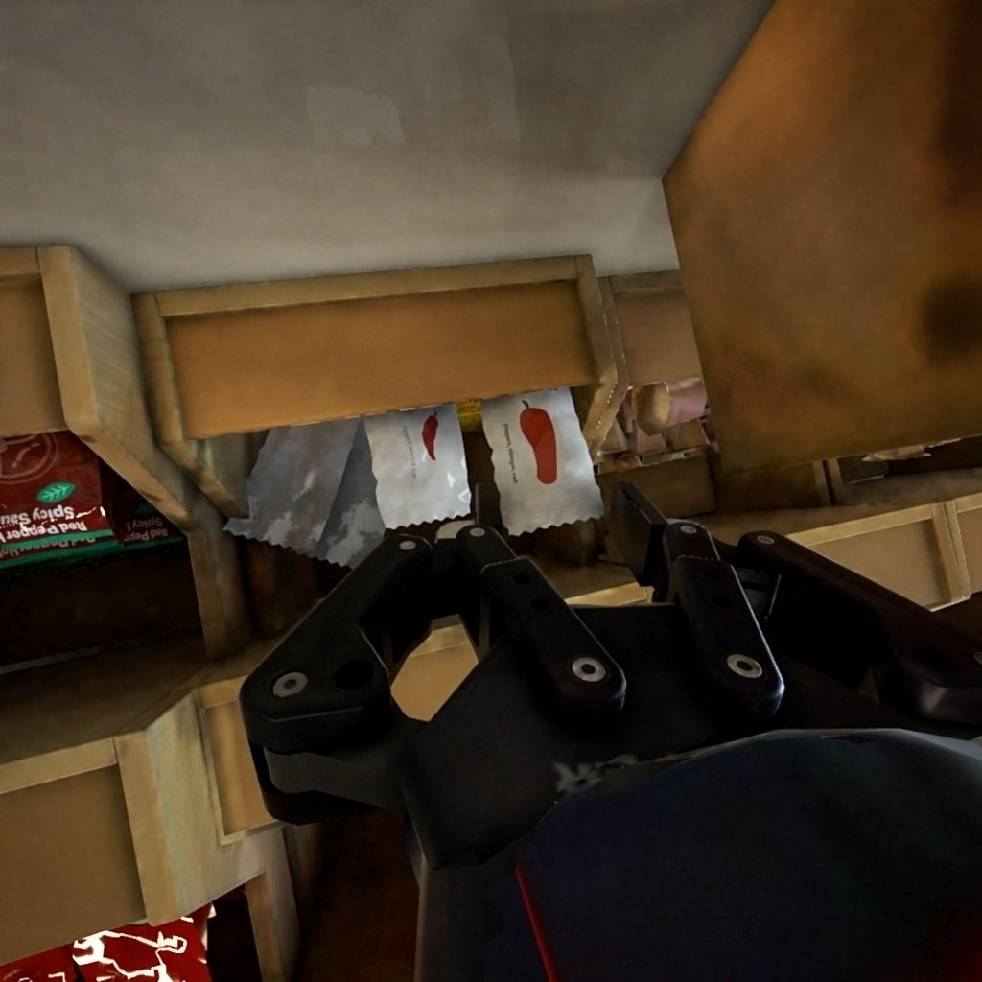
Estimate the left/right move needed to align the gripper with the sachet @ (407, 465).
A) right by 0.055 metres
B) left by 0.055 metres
B

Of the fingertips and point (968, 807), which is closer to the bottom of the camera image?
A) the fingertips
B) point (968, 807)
B

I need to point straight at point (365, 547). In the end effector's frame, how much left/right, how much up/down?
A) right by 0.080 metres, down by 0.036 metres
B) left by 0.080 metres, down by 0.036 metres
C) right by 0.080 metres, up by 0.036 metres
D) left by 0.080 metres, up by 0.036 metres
B

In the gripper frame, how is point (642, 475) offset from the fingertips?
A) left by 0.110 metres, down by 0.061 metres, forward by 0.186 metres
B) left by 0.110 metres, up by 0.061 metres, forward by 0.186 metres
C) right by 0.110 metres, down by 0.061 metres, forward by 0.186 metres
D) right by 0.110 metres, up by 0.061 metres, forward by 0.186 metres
C

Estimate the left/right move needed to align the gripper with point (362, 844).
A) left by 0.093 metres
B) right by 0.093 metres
A

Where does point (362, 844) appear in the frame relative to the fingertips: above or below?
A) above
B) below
B

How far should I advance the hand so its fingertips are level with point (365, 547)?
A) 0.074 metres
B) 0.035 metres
B

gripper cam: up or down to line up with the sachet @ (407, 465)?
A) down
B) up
B

